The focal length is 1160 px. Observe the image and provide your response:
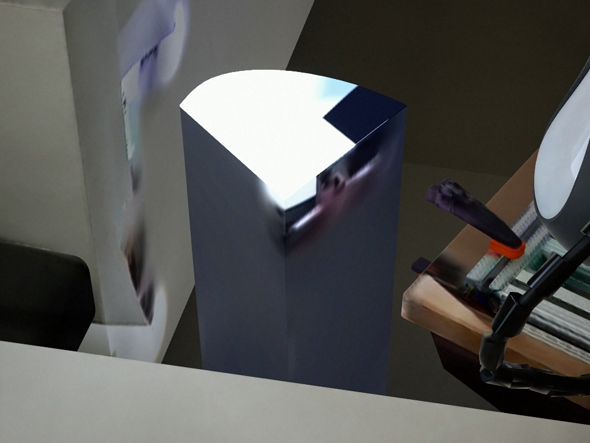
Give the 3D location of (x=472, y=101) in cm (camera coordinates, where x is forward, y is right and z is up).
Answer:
(250.1, 38.5, 25.9)

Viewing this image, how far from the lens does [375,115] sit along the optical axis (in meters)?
1.365

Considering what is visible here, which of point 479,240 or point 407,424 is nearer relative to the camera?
point 407,424

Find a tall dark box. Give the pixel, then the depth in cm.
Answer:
(264, 251), 135.1 cm

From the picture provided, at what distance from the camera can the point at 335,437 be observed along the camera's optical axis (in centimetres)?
91.6

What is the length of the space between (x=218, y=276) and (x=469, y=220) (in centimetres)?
53.1

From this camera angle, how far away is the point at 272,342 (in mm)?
1452

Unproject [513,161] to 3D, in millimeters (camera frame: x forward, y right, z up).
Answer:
(2347, 444, 122)

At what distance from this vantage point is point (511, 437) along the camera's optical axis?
0.917 m

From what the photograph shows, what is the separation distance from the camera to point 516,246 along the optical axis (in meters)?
1.029

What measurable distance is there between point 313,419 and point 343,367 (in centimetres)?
64.8

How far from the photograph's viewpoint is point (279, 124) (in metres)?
1.355

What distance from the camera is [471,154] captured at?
2.364 meters

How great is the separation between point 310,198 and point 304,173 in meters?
0.031

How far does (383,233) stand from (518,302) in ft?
3.037

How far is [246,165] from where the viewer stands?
130.0 cm

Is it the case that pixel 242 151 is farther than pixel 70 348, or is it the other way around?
pixel 70 348

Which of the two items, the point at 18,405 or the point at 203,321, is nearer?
the point at 18,405
